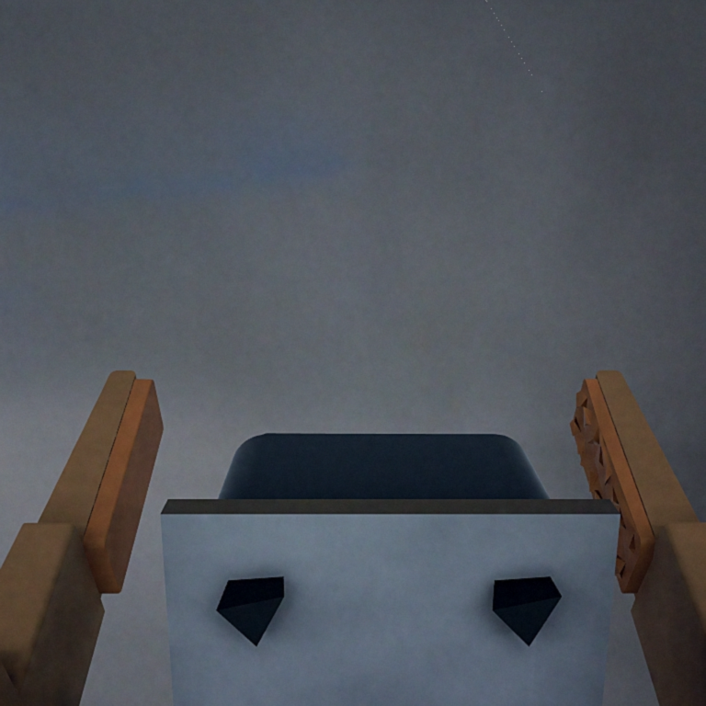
Please report the distance between the lens and the point at (202, 672). Tell me briefly.
Maybe 50 millimeters.

the depth at the point at (134, 491)? Tell me briefly.
124 millimeters, roughly.

What distance is the point at (52, 527) from the camera at? Tell me briefly.
Close to 105 millimeters.

Please report the distance between the lens and the point at (20, 564). Tell me briefly.
Somewhere near 100 millimeters.

What's the distance from my viewpoint to the point at (235, 591)? Tell me briefly.
I'd say 47 millimeters.

